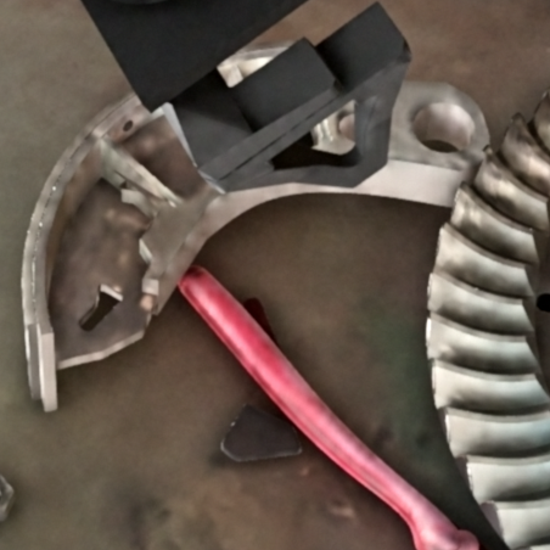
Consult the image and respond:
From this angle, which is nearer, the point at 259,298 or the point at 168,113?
the point at 168,113

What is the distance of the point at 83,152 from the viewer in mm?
797

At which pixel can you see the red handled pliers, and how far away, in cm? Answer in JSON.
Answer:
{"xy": [268, 362], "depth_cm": 80.0}

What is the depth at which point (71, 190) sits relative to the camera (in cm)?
79.6

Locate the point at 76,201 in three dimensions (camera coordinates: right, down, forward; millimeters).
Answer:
(-72, -27, 808)

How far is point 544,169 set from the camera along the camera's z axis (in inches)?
32.22

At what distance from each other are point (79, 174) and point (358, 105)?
0.637 feet

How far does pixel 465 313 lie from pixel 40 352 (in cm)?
15.0

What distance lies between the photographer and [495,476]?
2.473 feet

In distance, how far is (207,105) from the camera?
620 mm

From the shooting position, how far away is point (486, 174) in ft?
2.70

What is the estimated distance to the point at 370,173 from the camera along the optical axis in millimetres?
687

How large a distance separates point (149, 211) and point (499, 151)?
0.14m

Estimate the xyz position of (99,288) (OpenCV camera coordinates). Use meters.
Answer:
(-0.063, 0.005, 0.798)

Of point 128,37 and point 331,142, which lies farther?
point 331,142

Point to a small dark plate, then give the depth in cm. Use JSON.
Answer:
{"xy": [276, 433], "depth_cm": 79.5}

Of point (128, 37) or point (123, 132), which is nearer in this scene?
point (128, 37)

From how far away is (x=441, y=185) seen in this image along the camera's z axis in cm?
83.1

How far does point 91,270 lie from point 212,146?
194 mm
